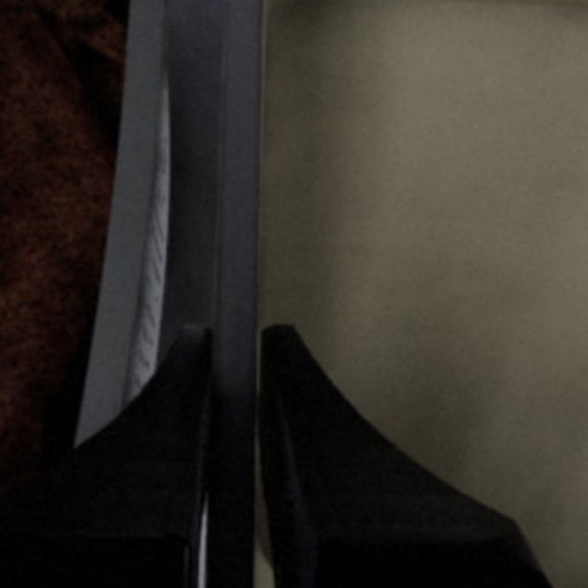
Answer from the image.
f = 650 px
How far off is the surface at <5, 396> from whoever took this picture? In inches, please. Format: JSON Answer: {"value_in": 8.6}
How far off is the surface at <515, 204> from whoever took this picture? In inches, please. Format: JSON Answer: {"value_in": 14.0}
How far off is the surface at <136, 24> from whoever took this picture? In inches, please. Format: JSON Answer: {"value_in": 7.2}
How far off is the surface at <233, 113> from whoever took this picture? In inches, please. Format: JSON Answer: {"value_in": 4.6}
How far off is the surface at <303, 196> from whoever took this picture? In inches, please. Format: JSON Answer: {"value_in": 13.5}
